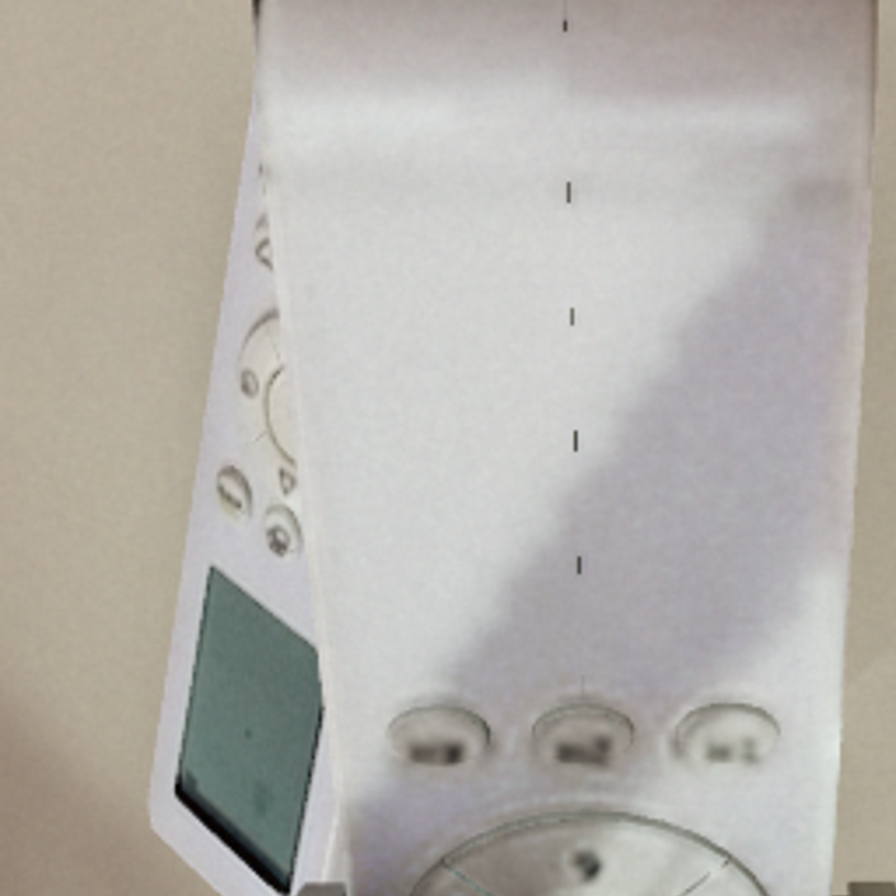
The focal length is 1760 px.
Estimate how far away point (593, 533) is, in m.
0.13
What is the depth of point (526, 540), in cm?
13.0
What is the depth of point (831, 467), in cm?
12.7
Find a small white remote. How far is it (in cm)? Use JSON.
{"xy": [540, 131], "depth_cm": 11.5}
